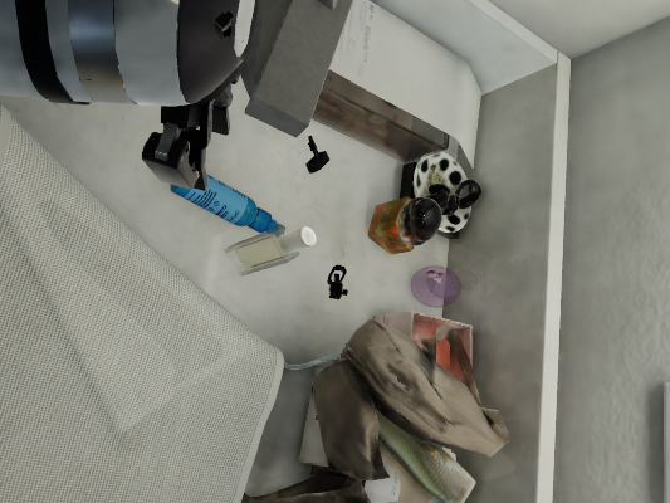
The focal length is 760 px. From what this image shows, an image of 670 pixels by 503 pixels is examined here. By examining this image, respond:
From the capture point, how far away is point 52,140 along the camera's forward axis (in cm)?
66.6

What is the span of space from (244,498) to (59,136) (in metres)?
0.373

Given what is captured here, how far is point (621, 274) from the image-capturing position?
783 millimetres

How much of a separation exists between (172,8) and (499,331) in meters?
0.624

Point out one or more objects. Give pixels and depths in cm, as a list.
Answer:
- translucent purple disc [436, 286]: 88.5 cm
- white paper [382, 52]: 83.8 cm
- clear glass bottle [268, 243]: 70.1 cm
- brown bag [358, 385]: 68.6 cm
- orange bottle [381, 224]: 86.8 cm

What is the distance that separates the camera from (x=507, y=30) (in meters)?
0.866

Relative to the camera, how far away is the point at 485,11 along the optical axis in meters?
0.841

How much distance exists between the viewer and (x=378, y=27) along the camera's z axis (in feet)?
2.761

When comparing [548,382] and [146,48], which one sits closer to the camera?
[146,48]

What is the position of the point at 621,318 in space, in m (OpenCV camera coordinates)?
(0.284, 0.067, 0.767)

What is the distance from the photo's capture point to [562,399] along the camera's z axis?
0.792 m

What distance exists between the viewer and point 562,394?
794 mm

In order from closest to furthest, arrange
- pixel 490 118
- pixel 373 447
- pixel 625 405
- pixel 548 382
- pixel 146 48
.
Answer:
pixel 146 48, pixel 373 447, pixel 625 405, pixel 548 382, pixel 490 118

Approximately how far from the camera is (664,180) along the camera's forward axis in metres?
0.778

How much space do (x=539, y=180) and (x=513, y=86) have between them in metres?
0.151

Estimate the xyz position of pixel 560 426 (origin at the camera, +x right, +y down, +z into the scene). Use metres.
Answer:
(0.228, 0.178, 0.784)

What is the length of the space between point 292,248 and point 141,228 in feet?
0.470

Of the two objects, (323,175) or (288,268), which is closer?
(288,268)
